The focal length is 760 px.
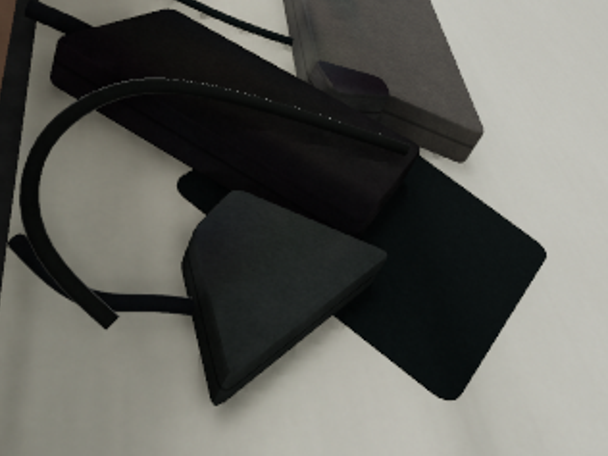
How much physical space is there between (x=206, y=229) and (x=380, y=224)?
0.109m

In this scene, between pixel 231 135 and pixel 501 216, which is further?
pixel 501 216

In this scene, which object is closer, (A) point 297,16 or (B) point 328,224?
(B) point 328,224

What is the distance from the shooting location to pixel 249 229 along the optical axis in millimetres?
310

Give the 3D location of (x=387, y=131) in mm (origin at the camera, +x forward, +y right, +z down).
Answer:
(397, 45, -51)

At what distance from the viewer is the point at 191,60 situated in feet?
1.231

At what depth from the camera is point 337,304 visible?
0.313 meters

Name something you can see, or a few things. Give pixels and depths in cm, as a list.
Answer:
- grey flat box (393, 47): 47.4 cm
- dark grey adapter (260, 251): 30.3 cm

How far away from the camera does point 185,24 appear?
39.8 cm

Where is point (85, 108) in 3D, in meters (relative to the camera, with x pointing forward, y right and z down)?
(0.308, -0.085, -0.047)

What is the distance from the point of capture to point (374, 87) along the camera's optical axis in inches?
16.63

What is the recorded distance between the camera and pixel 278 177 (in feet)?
1.115

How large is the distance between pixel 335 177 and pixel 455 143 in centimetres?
12.3

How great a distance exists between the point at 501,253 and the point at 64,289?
22.9 cm

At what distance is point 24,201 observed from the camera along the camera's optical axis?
0.277 m

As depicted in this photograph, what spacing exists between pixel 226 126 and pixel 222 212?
54 mm

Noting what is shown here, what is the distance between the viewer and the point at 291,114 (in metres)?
0.355

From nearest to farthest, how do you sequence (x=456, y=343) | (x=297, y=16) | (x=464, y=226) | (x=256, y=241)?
(x=256, y=241)
(x=456, y=343)
(x=464, y=226)
(x=297, y=16)
